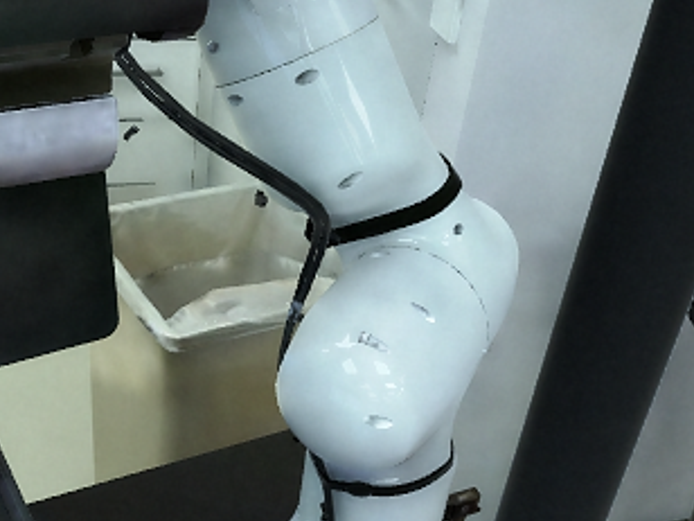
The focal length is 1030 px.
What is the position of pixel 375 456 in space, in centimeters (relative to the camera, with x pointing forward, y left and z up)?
(59.8, -1.6, -11.4)

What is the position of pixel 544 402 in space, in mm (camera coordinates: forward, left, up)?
(313, -60, -43)

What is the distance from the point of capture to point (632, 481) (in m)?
2.013

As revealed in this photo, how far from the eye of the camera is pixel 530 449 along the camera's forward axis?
12.70 inches

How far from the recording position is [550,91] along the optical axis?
4.685 ft

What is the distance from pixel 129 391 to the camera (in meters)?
1.719

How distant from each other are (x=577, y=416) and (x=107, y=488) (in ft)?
2.725

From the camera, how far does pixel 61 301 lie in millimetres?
132

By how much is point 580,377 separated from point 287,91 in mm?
338

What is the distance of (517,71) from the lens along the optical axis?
1390 millimetres

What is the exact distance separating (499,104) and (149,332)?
1.988ft

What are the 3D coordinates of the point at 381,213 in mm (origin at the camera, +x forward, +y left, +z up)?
(670, -23, 31)

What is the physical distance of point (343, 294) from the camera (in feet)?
2.052

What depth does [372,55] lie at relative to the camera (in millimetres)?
606

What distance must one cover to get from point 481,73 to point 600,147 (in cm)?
25.5

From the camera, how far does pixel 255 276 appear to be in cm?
199.9

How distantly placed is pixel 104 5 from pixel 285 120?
50.9cm

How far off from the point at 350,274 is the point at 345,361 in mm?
87
